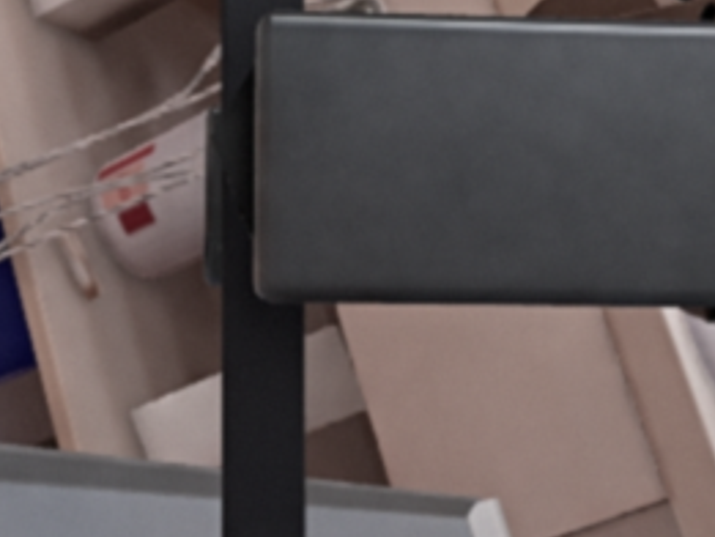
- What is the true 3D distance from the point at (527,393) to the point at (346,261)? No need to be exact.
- approximately 0.95 m
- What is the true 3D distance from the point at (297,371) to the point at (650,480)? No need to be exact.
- approximately 0.89 m
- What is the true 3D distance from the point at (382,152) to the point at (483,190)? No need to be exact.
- approximately 0.01 m
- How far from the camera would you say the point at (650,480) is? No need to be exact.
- approximately 1.04 m
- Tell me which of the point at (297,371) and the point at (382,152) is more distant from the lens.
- the point at (297,371)
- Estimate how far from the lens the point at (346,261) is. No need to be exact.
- approximately 0.15 m
